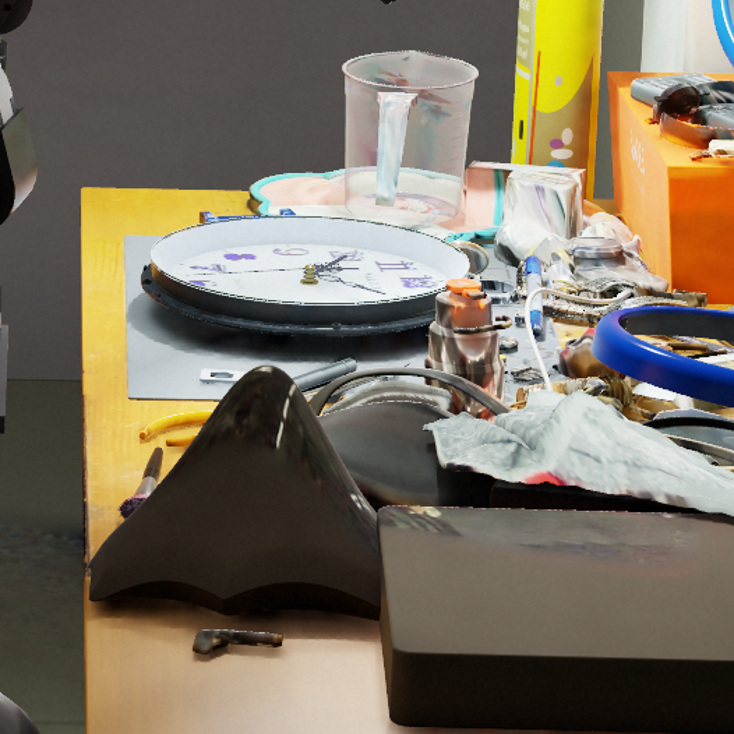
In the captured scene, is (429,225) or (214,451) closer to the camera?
(214,451)

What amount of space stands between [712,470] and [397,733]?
389 mm

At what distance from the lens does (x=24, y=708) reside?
5.49 metres

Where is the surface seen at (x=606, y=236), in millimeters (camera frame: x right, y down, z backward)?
(179, -97, -3946)

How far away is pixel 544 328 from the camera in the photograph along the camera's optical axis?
3781mm

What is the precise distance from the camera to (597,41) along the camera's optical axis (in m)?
4.03

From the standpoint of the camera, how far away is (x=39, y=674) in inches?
219.90

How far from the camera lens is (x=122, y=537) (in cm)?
321.8

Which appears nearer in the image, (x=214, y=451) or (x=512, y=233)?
(x=214, y=451)

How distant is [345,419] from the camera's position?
11.283ft

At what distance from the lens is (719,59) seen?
13.505ft

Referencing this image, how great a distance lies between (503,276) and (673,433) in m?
0.43

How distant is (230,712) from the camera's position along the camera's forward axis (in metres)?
3.02

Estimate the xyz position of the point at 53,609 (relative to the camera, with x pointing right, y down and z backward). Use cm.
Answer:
(-34.1, 26.4, -578.3)

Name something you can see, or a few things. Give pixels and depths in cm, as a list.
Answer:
- clear measuring jug (410, 129): 396.5 cm
- grey cloth (503, 450): 331.2 cm
- white wall clock (346, 267): 376.4 cm
- yellow spray can (550, 140): 403.3 cm

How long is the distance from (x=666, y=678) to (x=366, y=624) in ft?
0.79

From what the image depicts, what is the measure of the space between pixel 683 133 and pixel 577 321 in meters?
0.18
